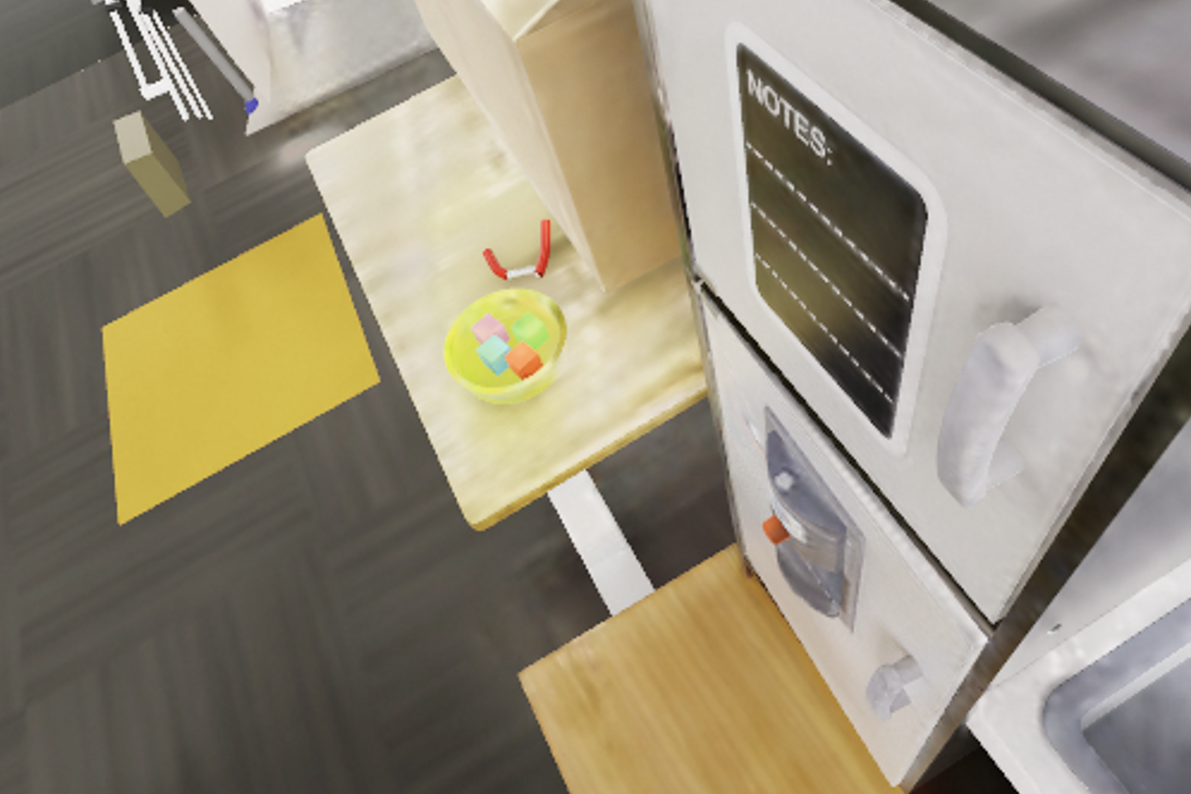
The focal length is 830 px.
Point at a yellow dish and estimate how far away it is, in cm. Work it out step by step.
Pixel: (512, 302)
Endpoints: (445, 346), (566, 346)
Apparent size = 566 - 445 = 121 px
Actual size ≈ 12.8 cm
Distance = focal length · actual size / apparent size = 830 · 12.8 / 121 = 87.8 cm
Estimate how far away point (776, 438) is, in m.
0.543
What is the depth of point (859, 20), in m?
0.250
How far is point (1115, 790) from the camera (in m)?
0.419
